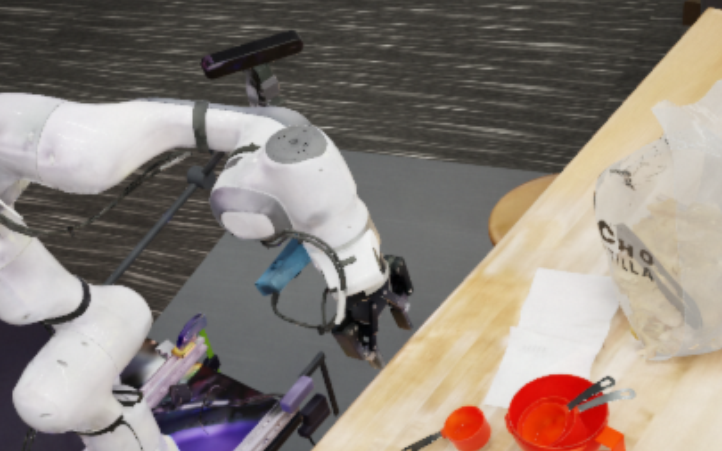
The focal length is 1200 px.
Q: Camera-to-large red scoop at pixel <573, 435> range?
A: 5.3 feet, roughly.
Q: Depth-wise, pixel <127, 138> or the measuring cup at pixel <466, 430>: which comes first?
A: pixel <127, 138>
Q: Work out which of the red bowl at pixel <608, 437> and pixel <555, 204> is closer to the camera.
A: The red bowl at pixel <608, 437>, it seems.
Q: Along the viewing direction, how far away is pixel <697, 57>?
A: It's roughly 7.8 feet from the lens.
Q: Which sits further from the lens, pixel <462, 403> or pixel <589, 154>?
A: The farther one is pixel <589, 154>.
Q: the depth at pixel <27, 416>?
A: The depth is 5.5 feet.
